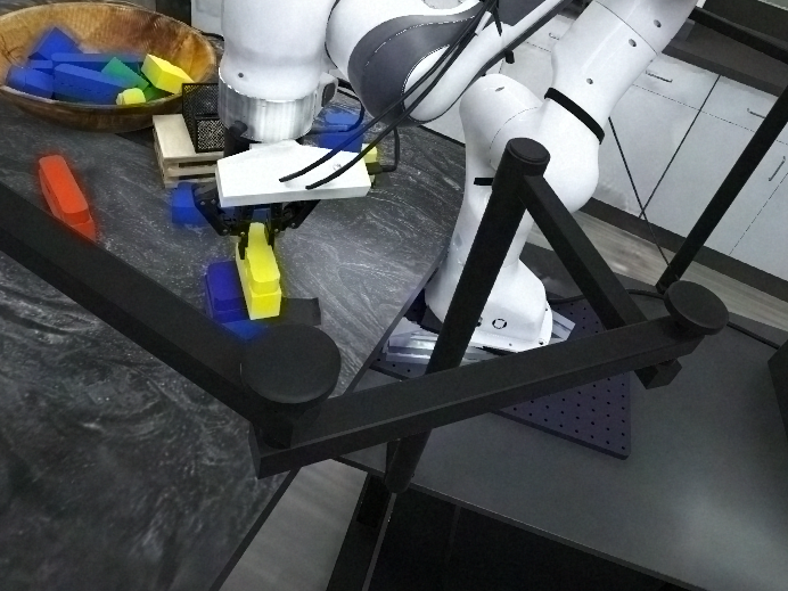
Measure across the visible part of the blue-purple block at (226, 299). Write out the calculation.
Physical size ≈ 7.3 cm
Endpoints: (218, 261), (231, 322)
Size in the image = sqrt((231 - 218)^2 + (322 - 261)^2) = 62 px
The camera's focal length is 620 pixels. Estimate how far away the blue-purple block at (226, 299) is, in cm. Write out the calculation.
Distance = focal length * physical size / size in the image = 620 * 7.3 / 62 = 73.0 cm
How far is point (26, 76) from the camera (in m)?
0.967
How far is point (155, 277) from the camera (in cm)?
79.5
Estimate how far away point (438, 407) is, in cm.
29.0
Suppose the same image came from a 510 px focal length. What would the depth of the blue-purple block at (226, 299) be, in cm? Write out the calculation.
Distance = focal length * physical size / size in the image = 510 * 7.3 / 62 = 60.0 cm
